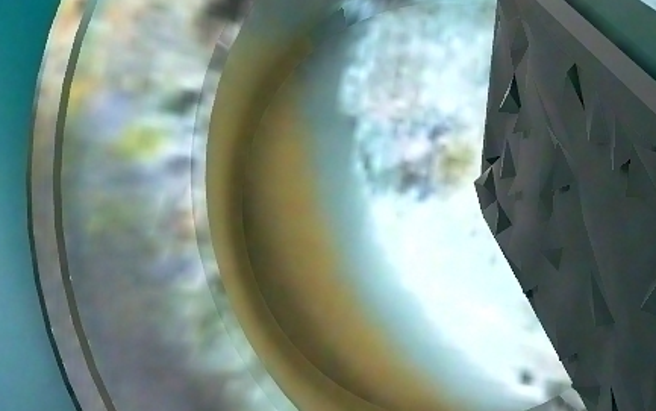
camera depth of the spot at (x=347, y=325) - 128mm.
the spot at (x=417, y=319) range from camera - 129mm.
the spot at (x=558, y=329) or the spot at (x=385, y=238) farther away - The spot at (x=385, y=238).
the spot at (x=347, y=325) to the spot at (x=417, y=319) straight line - 8mm.
line length the spot at (x=385, y=238) to the spot at (x=558, y=329) - 54mm.
the spot at (x=487, y=340) camera range - 129mm.
sensor-to-spot at (x=381, y=346) distance - 128mm.
sensor-to-spot at (x=2, y=105) distance - 137mm.
